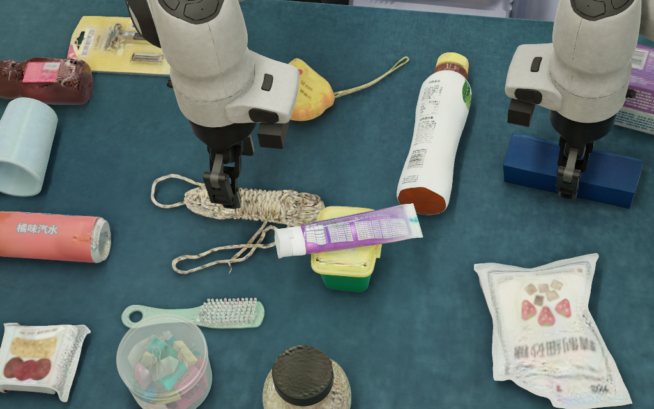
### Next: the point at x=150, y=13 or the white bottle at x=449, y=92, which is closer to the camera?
the point at x=150, y=13

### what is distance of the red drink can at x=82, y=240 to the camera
1.53 m

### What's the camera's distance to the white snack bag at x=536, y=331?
1.44 m

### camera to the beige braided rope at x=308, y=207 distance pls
1.55 m

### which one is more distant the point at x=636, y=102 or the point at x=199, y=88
the point at x=636, y=102

